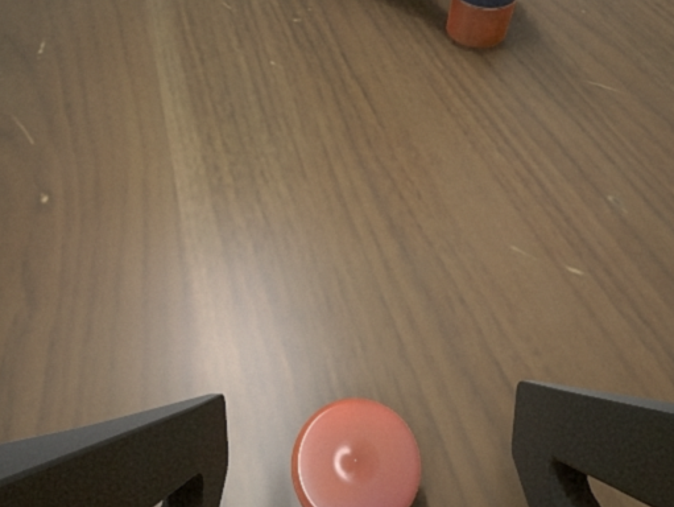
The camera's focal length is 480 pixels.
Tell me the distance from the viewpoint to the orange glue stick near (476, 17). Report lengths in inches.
Around 8.0 inches.
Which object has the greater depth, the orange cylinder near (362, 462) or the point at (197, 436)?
I think the orange cylinder near (362, 462).
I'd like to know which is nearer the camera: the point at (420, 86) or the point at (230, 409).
Pretty sure it's the point at (230, 409).
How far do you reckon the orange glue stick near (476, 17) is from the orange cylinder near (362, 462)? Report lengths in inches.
Approximately 7.3 inches.
